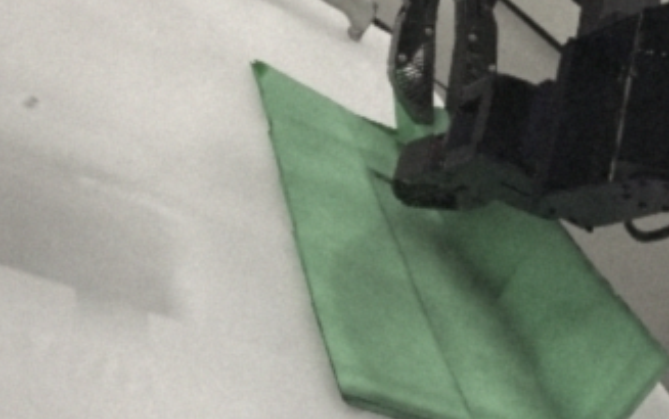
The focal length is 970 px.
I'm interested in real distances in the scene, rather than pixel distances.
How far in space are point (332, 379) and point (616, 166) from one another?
16.5cm

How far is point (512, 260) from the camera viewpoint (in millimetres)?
633

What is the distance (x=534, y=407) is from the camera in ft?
1.749

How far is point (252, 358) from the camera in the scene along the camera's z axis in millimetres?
441

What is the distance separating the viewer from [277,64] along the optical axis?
2.864 feet

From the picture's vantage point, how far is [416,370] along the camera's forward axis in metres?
0.489

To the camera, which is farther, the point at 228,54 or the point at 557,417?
the point at 228,54

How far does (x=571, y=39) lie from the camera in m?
0.506

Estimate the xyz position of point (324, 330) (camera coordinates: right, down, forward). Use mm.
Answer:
(-4, 59, 481)

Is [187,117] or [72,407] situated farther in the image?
[187,117]

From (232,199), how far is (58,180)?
0.114 meters

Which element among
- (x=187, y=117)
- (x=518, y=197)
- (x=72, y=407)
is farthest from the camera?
(x=187, y=117)

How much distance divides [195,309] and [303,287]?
88 millimetres

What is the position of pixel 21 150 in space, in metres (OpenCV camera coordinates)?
(-0.152, -0.030, 0.495)

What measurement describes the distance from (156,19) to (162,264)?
0.376 meters

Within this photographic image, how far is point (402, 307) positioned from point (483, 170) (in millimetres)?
90

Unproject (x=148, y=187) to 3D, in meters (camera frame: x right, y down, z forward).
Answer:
(-0.098, -0.013, 0.532)

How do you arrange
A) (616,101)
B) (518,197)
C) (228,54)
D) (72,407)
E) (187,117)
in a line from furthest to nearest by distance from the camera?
1. (228,54)
2. (187,117)
3. (518,197)
4. (616,101)
5. (72,407)

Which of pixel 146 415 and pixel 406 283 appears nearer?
pixel 146 415

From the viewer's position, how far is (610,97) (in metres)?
0.506

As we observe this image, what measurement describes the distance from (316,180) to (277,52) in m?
0.296

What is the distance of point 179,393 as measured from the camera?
1.290 feet

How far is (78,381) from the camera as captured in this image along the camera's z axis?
0.370 metres
